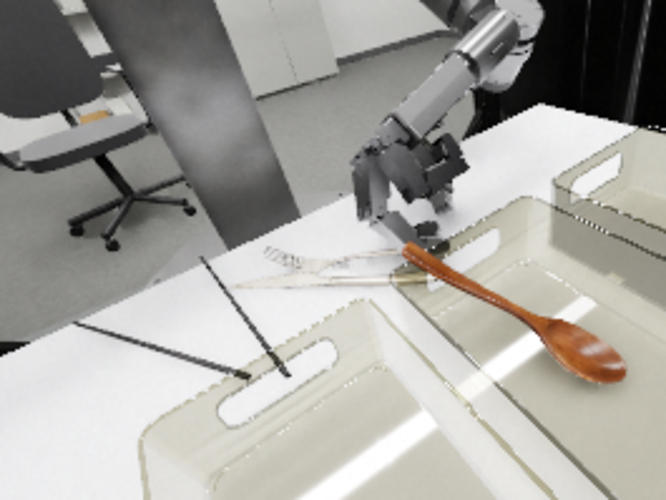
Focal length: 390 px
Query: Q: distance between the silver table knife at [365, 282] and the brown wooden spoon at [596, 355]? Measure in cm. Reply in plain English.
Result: About 21.5cm.
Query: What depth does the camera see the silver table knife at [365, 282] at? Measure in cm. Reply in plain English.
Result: 39.2cm or so.
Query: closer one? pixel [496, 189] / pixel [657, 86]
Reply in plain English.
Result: pixel [496, 189]
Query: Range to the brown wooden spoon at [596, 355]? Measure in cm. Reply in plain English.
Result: It's roughly 25.5cm from the lens.
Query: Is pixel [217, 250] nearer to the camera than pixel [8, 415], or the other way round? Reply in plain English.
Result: Should be pixel [8, 415].
